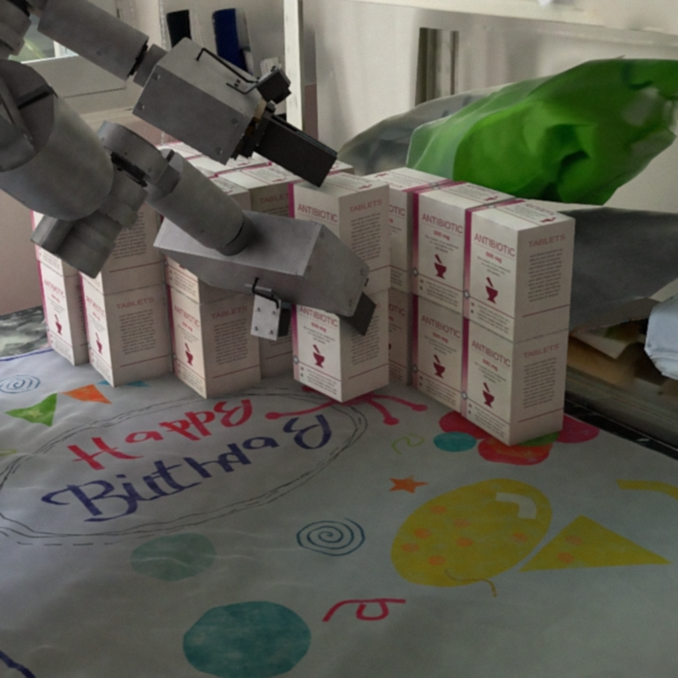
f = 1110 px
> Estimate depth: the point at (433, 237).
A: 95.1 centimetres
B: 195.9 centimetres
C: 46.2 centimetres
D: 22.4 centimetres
A
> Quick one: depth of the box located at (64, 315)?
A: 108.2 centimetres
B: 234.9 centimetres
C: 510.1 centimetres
A
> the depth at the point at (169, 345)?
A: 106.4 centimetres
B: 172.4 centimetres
A
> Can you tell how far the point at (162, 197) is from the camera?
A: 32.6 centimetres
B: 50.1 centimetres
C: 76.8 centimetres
C
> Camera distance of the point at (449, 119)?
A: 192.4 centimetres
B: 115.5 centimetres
B
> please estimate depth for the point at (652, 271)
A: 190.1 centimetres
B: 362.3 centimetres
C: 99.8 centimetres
C
